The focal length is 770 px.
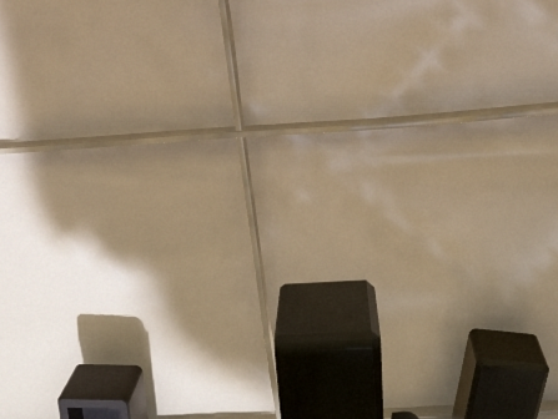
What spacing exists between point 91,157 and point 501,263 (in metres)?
0.084

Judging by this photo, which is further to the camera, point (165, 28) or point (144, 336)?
point (144, 336)

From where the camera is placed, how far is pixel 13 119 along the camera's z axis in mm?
149

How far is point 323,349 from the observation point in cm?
8.3

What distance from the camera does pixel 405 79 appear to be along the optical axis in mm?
139

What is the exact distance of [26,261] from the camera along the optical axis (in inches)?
6.42

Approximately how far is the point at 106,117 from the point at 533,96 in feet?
0.264

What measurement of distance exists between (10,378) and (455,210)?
0.105 meters

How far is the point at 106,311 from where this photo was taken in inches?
6.54

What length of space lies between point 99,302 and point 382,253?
0.061m

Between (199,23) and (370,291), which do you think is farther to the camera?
(199,23)

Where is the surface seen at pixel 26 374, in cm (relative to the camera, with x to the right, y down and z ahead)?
(-5.6, 3.7, 17.6)

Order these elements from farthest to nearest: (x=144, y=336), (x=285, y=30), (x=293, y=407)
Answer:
(x=144, y=336) > (x=285, y=30) > (x=293, y=407)

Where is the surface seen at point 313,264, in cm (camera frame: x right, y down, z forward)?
(0.7, 1.1, 15.8)

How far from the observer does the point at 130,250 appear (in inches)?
6.29

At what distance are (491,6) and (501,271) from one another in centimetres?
5.3

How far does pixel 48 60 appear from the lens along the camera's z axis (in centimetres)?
14.4

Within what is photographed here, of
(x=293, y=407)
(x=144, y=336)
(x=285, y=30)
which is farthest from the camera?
(x=144, y=336)

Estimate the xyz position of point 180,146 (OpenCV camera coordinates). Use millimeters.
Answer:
(-19, -12, 149)

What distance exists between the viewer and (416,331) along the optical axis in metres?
0.161

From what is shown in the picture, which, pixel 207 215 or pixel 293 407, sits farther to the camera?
pixel 207 215

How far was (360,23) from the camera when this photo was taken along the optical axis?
0.446 ft

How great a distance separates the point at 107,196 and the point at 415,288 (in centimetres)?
6.5
